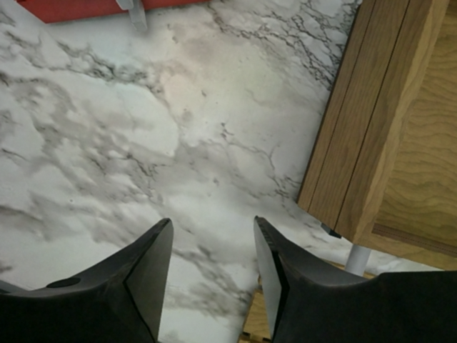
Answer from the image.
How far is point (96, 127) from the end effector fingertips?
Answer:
160 millimetres
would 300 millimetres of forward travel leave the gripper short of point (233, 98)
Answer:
no
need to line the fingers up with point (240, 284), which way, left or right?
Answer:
right
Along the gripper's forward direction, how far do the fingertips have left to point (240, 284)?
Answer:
10 millimetres
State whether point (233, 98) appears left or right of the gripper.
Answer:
right
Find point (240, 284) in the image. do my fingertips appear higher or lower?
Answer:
higher
